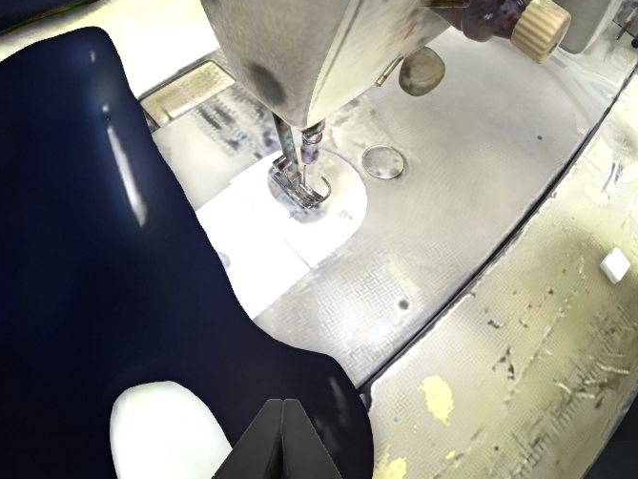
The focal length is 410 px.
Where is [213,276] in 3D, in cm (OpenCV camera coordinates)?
(-4.8, 1.7, 18.4)

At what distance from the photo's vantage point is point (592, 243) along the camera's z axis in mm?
208

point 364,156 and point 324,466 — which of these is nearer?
point 324,466

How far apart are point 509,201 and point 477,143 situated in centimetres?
4.2

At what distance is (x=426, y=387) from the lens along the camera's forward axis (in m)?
0.173

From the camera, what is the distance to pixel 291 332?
0.182m

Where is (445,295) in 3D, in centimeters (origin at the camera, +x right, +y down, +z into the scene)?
(6.1, 2.7, 19.2)

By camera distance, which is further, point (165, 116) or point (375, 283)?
point (165, 116)

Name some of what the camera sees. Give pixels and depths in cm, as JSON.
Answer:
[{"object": "cream ribbed knob", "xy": [537, 33], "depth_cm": 8.7}, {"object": "sewing machine slide plate", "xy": [263, 261], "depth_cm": 19.5}]

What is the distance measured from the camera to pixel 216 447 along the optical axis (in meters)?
0.158

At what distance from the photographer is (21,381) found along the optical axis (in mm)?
152

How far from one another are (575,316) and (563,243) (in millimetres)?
42

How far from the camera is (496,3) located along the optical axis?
0.090m

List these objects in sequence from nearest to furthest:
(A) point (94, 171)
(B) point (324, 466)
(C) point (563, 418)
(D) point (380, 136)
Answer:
1. (B) point (324, 466)
2. (C) point (563, 418)
3. (A) point (94, 171)
4. (D) point (380, 136)

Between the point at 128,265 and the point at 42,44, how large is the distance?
0.751 feet

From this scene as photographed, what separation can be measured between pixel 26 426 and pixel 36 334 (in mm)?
45

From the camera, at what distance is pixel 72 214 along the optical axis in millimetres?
191

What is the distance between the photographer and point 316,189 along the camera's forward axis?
214mm
